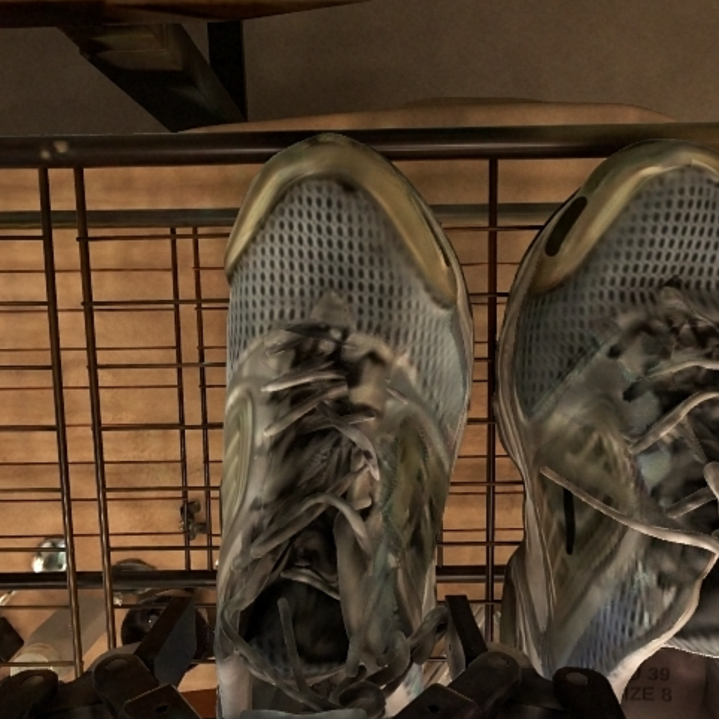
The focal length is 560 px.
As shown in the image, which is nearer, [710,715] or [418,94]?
[710,715]

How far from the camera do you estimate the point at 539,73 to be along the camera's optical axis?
4.228 ft

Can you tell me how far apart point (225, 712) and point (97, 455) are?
0.132 metres

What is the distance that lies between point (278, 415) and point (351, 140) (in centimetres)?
10.2

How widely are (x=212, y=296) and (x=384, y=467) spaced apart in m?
0.426

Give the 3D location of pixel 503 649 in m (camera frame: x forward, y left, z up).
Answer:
(0.159, -0.042, -0.085)

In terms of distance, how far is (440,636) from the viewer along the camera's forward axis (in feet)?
0.590

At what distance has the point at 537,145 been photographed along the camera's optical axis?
0.815ft

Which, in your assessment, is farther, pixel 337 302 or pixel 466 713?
pixel 337 302

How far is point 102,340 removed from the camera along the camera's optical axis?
57.6 cm

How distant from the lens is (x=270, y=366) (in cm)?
19.5

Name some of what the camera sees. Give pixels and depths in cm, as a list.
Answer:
- shoe rack (419, 142): 24.9 cm

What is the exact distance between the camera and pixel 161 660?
15.7 cm

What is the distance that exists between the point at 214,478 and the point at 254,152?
0.412 meters

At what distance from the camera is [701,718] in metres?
0.228

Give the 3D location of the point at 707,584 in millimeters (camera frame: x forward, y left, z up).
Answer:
(169, -108, -70)

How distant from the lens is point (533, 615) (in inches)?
9.38
